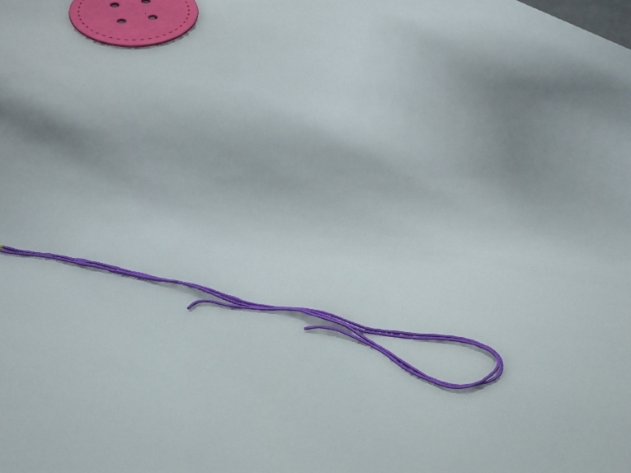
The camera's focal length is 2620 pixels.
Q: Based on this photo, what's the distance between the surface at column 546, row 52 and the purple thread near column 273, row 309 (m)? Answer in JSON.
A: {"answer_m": 0.32}
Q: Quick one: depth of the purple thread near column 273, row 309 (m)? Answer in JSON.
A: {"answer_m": 1.41}
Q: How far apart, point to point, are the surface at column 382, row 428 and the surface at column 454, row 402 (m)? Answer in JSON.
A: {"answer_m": 0.04}
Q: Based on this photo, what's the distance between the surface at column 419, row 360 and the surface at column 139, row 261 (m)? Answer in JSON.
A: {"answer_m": 0.17}
